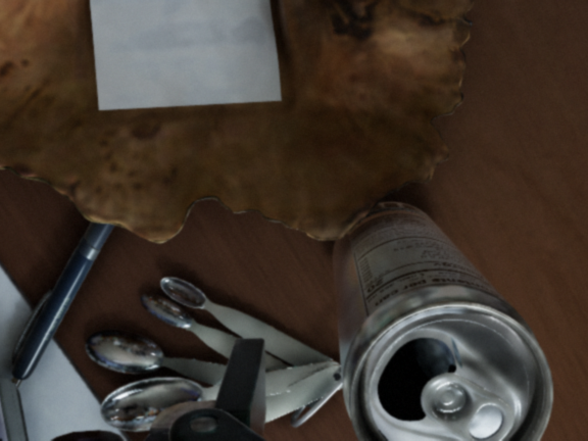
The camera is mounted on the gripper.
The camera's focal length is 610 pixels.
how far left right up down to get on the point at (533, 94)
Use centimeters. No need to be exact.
right 8; up 7
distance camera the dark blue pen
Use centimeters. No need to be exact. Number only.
30
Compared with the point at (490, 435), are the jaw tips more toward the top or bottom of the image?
top
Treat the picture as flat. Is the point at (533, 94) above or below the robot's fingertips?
above
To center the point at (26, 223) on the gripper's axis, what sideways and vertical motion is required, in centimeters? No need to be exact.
left 17; up 0
